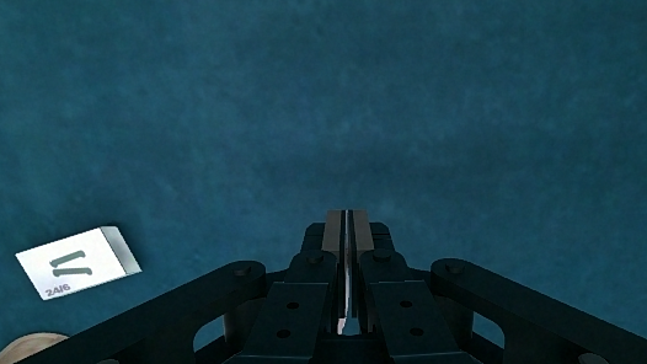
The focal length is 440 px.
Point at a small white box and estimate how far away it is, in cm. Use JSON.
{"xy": [60, 271], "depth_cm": 26.9}
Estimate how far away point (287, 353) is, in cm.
7.3
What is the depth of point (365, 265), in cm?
11.3
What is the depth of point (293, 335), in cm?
7.7
